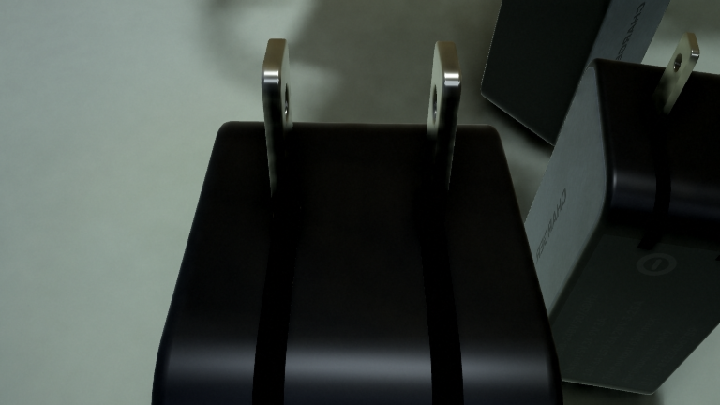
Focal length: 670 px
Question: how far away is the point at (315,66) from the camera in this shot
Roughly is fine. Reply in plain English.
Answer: The camera's distance to the point at (315,66) comes out to 0.22 m.

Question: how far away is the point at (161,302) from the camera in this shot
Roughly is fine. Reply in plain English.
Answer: The scene depth at the point at (161,302) is 0.16 m.

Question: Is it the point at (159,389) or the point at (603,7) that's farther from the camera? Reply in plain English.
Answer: Of the pair the point at (159,389) and the point at (603,7), the one farther out is the point at (603,7).

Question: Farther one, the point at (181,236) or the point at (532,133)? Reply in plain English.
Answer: In this photo, of the point at (181,236) and the point at (532,133), the more distant one is the point at (532,133).

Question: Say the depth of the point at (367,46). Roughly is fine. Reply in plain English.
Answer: The distance between the lens and the point at (367,46) is 0.23 m.

